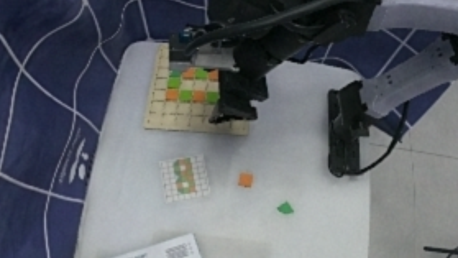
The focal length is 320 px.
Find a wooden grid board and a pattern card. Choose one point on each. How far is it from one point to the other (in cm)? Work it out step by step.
Wooden grid board: at (173, 119), depth ≈ 65.6 cm
Pattern card: at (186, 175), depth ≈ 62.7 cm
Difference across the image ≈ 12.1 cm
Depth difference = 65.6 − 62.7 = 2.9 cm
Straight-line distance = √(difference across the image² + depth difference²) = √(12.1² + 2.9²) = 12.4 cm
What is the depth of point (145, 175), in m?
0.63
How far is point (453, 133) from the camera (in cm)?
150.8
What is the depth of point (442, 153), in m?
1.47
